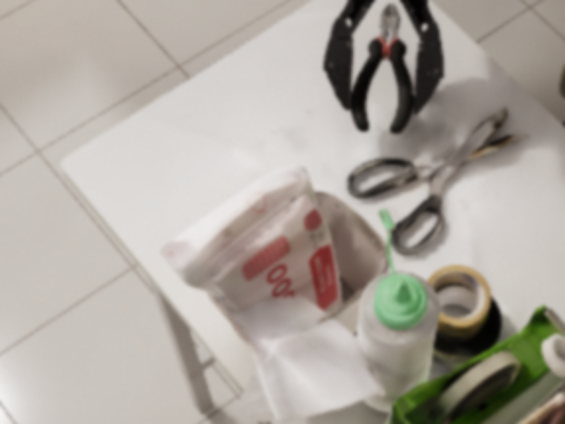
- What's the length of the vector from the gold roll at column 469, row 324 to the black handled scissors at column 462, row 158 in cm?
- 23.3 cm
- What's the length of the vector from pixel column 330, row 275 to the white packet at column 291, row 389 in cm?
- 15.2 cm
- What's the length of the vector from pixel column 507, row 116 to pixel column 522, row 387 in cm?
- 34.6 cm
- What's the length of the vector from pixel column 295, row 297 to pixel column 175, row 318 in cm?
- 54.7 cm
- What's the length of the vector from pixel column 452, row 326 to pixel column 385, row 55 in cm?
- 33.1 cm
